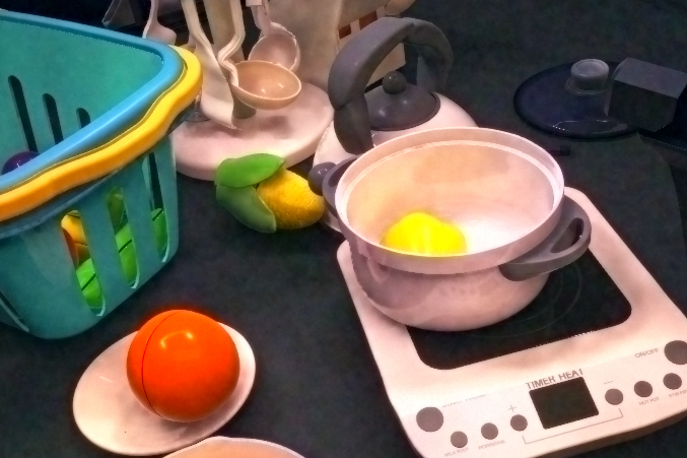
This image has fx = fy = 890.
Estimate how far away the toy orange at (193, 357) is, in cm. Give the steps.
True span ≈ 5.6 cm
Opposite edges: (172, 421), (207, 316)
Span in the image = √((207 - 172)² + (421 - 316)²) = 111 px
Depth = focal length · true span / span in the image = 890 · 5.6 / 111 = 44.9 cm
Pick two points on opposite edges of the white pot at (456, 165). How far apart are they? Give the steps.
True span ≈ 11.6 cm
Opposite edges: (353, 269), (564, 180)
Span in the image = √((564 - 353)² + (269 - 180)²) = 229 px
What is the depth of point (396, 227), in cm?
48.6
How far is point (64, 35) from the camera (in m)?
0.575
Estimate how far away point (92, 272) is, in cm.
54.4
